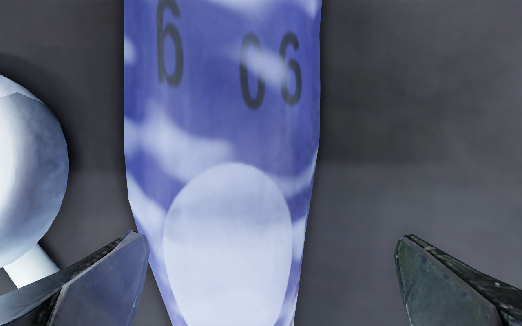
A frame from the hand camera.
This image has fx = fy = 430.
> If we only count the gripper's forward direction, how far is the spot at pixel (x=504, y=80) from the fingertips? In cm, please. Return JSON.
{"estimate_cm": 6.0}
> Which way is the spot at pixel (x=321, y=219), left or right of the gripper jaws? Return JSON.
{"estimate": "right"}
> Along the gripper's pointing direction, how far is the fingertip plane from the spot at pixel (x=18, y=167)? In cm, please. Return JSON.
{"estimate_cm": 1.3}
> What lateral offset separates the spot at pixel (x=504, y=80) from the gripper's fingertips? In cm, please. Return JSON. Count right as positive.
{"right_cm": 9.3}
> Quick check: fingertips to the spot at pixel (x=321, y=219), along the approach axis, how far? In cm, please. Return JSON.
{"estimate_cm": 2.9}
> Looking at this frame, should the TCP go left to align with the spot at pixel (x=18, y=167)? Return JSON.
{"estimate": true}
